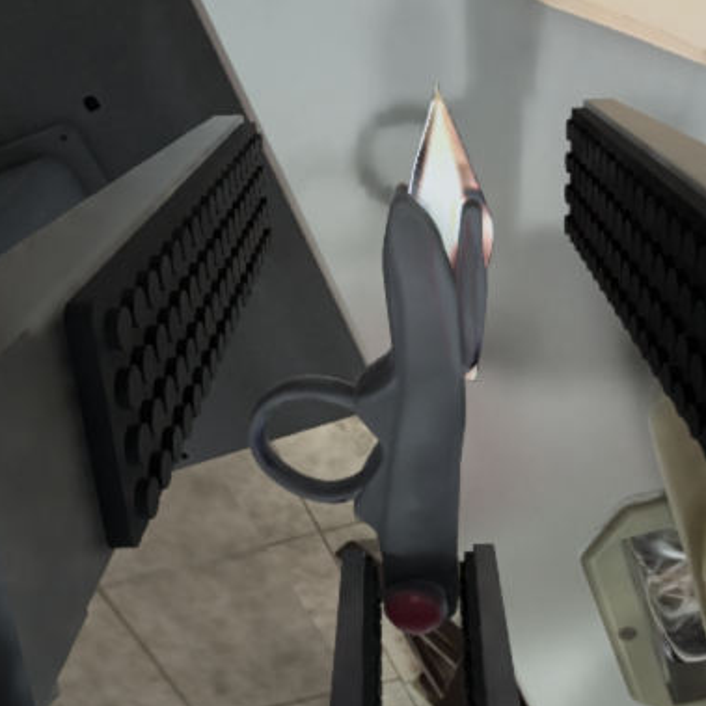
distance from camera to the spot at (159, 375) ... 75 mm
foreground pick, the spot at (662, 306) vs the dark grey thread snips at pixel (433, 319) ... the spot at (662, 306)
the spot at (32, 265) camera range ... 66 mm
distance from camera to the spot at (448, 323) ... 161 mm
